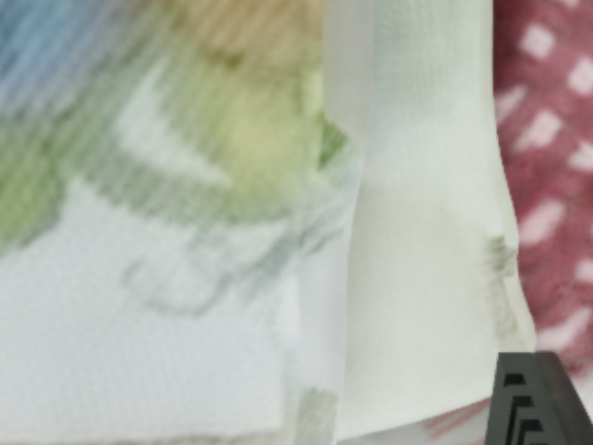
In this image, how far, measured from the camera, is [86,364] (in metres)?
0.172

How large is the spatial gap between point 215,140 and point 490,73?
0.053 meters

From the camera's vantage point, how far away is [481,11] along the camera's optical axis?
18.5 cm

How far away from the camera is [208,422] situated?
0.581 ft

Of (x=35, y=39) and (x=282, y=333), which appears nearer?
(x=35, y=39)

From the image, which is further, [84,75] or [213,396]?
[213,396]

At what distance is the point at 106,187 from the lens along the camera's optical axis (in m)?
0.158

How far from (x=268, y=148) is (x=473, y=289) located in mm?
62

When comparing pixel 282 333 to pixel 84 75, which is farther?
pixel 282 333

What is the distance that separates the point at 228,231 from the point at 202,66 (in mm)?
23

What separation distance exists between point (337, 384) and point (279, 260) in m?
0.026

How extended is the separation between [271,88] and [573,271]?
9.0 centimetres

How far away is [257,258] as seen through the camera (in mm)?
165

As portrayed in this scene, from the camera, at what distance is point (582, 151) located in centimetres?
20.9

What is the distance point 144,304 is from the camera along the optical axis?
167 mm

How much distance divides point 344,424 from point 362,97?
7.8cm

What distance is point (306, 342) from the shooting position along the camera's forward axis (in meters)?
0.173

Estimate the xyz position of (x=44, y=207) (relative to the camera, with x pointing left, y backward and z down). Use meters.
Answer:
(0.032, -0.159, -0.002)

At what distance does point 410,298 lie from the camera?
0.206 metres

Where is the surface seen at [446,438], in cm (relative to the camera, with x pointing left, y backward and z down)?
(-2.8, -24.1, 4.1)

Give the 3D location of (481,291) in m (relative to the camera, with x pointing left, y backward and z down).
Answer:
(-0.030, -0.206, 0.011)
